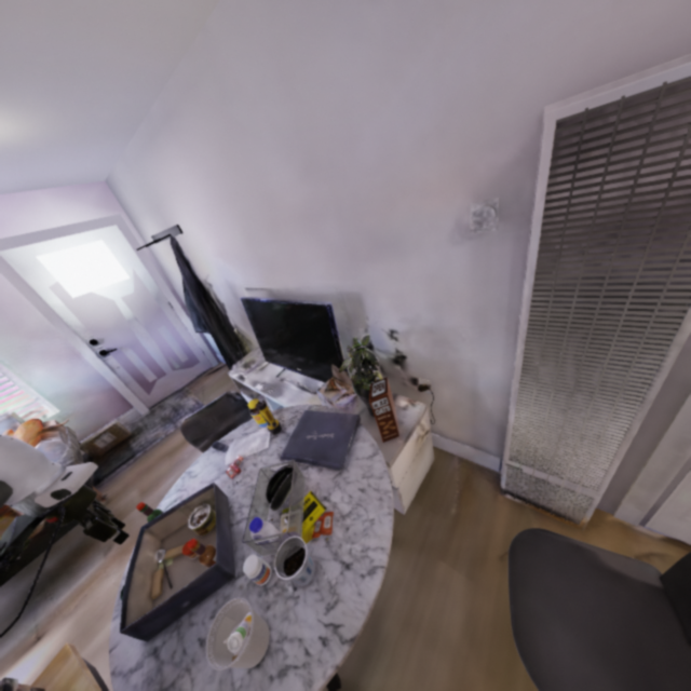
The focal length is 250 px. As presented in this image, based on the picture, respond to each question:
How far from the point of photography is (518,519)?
1329mm

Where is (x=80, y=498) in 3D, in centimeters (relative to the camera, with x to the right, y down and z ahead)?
(-58.9, 33.9, 54.8)

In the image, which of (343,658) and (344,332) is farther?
(344,332)

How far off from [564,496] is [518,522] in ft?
0.965

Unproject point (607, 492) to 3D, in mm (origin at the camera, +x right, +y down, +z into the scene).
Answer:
(1273, 716, 1199)

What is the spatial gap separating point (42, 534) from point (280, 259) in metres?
2.321

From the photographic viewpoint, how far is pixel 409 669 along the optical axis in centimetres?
101.9

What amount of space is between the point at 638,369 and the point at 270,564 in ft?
4.266

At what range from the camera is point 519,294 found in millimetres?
944

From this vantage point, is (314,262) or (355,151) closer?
(355,151)

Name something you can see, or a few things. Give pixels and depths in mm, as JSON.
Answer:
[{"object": "potted plant", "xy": [363, 380], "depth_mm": 1199}, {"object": "dark rectangular slab", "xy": [317, 449], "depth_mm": 1113}, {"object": "orange box", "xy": [383, 400], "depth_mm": 1104}, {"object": "clear rectangular bin", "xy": [261, 504], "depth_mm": 924}, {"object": "dark grey box", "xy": [134, 610], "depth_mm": 742}, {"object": "television", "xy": [284, 329], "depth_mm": 1690}]

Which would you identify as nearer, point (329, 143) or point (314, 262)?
point (329, 143)

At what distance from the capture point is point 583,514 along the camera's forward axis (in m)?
1.170

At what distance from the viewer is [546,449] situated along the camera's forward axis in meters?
1.087

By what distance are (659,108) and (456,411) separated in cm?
133.0

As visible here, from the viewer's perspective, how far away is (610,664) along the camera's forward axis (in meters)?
0.664

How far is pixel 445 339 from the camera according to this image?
125.2 cm

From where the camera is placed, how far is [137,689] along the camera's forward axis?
25.76 inches
